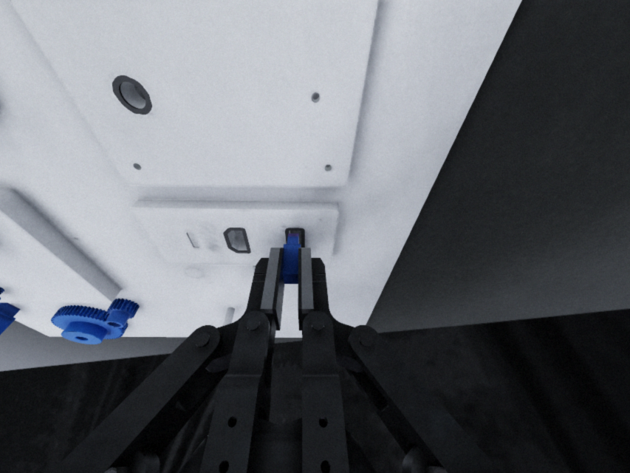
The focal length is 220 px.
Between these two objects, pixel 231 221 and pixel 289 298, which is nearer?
pixel 231 221

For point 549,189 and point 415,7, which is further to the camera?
point 549,189

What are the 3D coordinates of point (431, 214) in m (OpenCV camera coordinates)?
(0.075, -0.014, 0.151)

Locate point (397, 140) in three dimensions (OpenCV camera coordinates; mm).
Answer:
(38, -45, 108)

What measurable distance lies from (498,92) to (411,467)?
0.474 feet

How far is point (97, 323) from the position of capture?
0.22 m

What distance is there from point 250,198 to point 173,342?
292 mm

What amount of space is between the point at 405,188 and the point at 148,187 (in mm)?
142

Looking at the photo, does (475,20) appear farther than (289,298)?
No

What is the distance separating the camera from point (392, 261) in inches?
6.90

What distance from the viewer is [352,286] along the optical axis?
199mm

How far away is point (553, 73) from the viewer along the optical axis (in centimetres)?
9.8

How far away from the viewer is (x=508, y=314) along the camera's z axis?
261 millimetres

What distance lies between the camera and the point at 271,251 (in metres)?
0.12

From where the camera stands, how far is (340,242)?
15.8cm

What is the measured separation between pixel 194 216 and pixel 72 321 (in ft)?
0.71

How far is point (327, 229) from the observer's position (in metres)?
0.14
